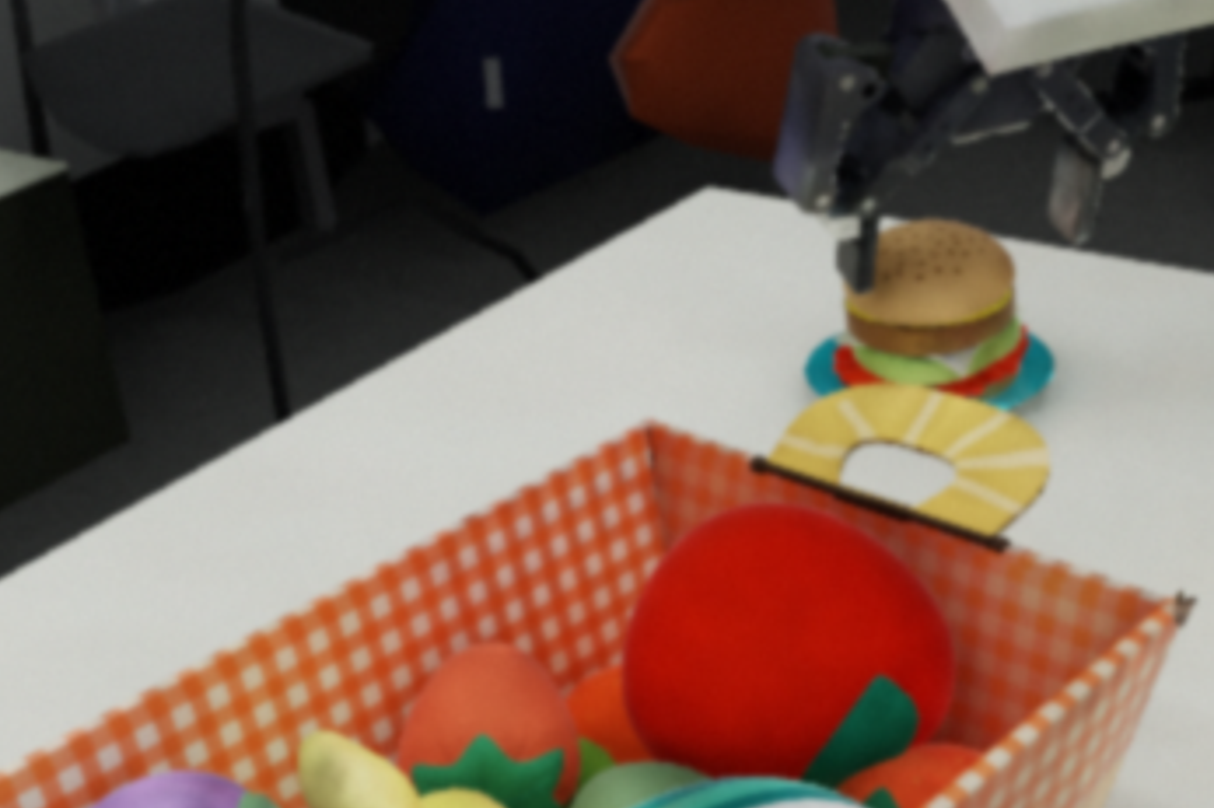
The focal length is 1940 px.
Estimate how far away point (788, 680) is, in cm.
46.3
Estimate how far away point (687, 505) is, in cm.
56.8
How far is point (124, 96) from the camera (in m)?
2.40
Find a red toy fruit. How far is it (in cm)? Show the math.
Pixel: (732, 680)
Edges: (626, 628), (954, 659)
Span in pixels = √((954 − 626)² + (659 − 628)²) = 329 px
Physical span ≈ 8.2 cm
Depth = focal length × physical span ÷ span in pixels = 1940 × 8.2 ÷ 329 = 48.4 cm
